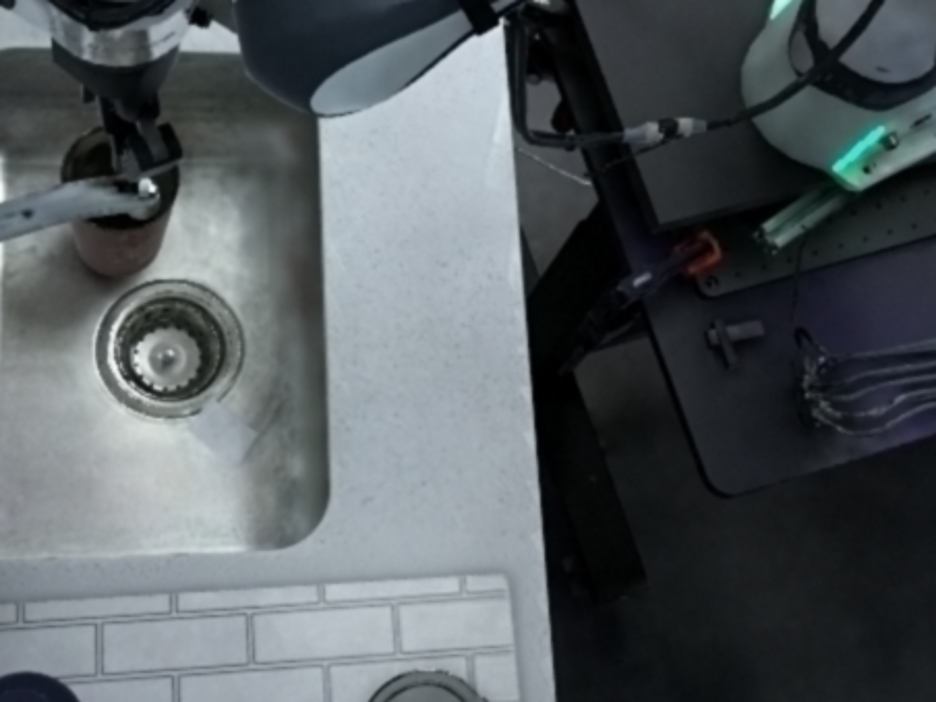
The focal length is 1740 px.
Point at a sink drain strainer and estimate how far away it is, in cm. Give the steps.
Pixel: (154, 363)
Opposite edges: (132, 388), (203, 317)
Apparent span = √((203 - 132)² + (388 - 317)²) = 100 px
Real span ≈ 8.2 cm
Depth = focal length × real span / apparent span = 1740 × 8.2 / 100 = 142.7 cm
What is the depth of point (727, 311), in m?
1.477
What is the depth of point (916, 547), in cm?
222.7
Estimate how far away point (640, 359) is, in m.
2.251
